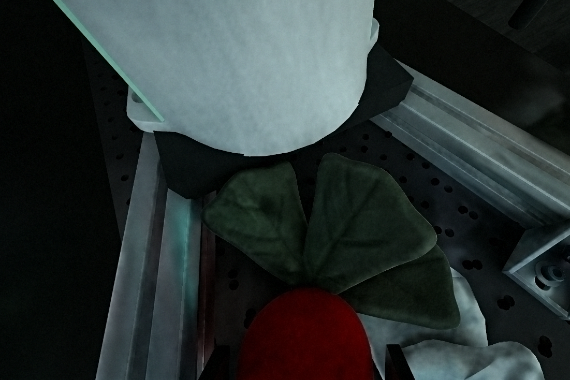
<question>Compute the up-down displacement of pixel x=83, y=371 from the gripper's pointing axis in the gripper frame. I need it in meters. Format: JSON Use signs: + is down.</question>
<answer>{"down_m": 0.034}</answer>
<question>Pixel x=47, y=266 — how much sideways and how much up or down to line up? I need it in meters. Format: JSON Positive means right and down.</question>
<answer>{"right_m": -0.206, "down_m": -0.019}</answer>
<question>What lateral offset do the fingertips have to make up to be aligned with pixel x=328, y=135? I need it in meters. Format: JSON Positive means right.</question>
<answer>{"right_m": 0.013}</answer>
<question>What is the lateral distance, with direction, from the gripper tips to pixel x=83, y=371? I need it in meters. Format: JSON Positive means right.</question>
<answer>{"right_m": -0.148}</answer>
